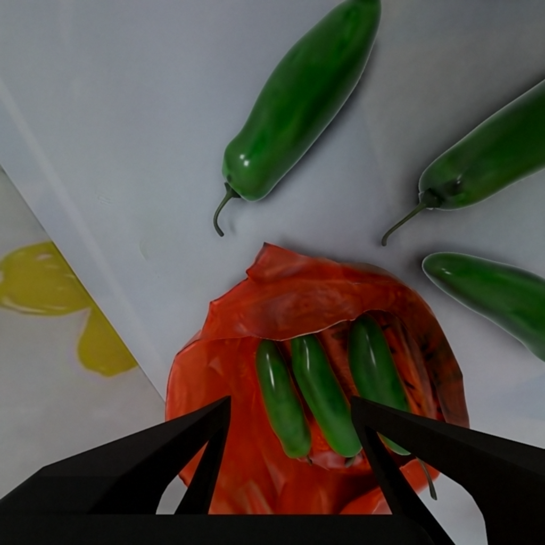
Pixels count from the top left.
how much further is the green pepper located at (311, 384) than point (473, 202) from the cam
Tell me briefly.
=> Roughly 38 mm farther from the camera.
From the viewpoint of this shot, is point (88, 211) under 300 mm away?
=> yep
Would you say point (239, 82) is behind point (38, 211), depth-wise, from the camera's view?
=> nope
